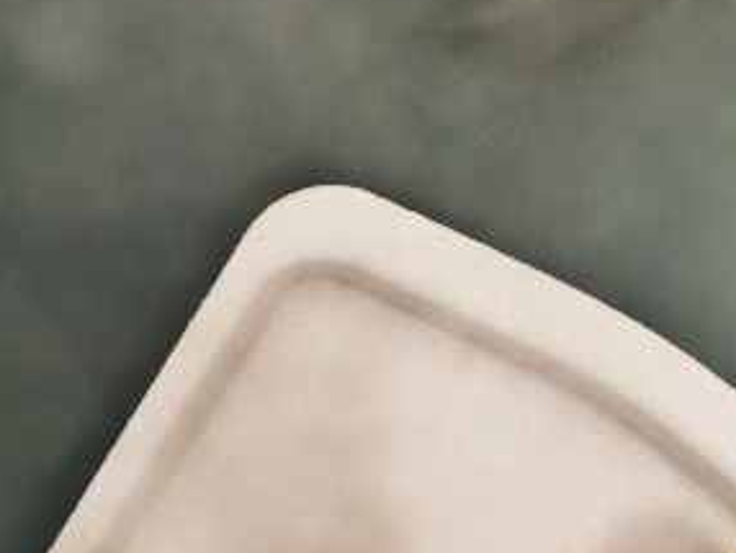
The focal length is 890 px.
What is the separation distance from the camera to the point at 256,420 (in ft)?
0.584

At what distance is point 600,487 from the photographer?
0.182m

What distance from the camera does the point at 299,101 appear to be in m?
0.170

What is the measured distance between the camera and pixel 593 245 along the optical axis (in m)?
0.176

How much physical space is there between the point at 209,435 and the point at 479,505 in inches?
2.21

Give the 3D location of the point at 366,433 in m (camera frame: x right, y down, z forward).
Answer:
(0.000, 0.031, 0.179)

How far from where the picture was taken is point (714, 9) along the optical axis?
0.553 ft

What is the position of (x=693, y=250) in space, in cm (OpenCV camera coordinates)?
(6.4, -0.5, 17.7)

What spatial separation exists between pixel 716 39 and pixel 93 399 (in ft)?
0.463

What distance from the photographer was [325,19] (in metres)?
0.168

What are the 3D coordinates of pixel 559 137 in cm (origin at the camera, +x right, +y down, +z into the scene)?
(3.7, -2.7, 17.2)

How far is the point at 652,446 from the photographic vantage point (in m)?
0.179

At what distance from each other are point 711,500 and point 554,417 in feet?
0.119

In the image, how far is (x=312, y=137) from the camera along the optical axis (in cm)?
17.2

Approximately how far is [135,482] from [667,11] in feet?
0.444

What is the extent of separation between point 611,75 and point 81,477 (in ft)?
0.436

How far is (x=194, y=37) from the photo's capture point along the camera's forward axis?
168mm
